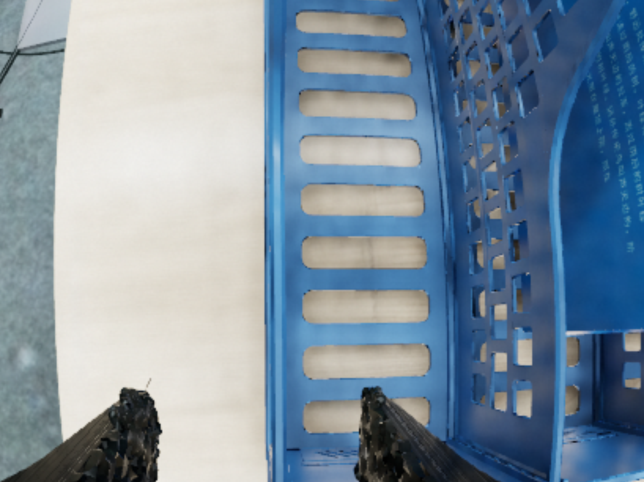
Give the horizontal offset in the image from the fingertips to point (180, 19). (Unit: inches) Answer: Left 1.7 inches.
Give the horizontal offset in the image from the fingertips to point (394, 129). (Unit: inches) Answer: Right 2.5 inches.
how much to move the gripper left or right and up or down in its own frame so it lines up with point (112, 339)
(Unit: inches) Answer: Left 2.6 inches and down 2.3 inches.
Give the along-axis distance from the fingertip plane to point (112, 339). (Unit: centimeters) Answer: 11.0 centimeters.
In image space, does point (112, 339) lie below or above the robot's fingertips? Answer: Above.
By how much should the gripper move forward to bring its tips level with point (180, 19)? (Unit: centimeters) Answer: 20.2 centimeters.
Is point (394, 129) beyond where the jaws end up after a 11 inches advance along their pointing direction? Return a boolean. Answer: False
